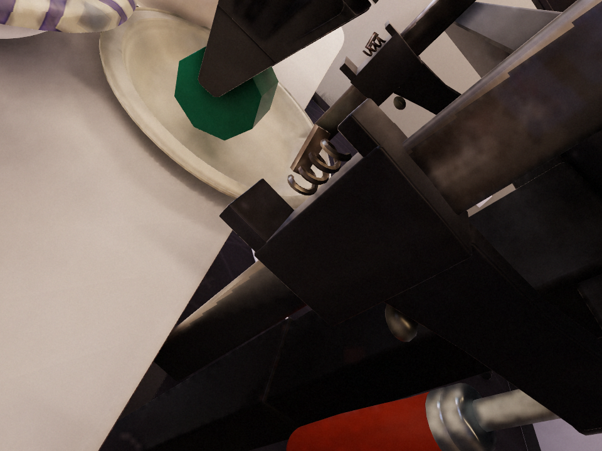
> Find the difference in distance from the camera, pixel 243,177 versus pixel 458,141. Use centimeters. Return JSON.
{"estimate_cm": 13.2}
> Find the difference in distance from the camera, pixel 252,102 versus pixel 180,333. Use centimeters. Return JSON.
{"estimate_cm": 3.0}
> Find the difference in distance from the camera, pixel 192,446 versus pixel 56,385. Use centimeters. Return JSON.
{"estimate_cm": 22.4}
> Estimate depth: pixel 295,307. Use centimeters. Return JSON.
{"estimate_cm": 9.5}
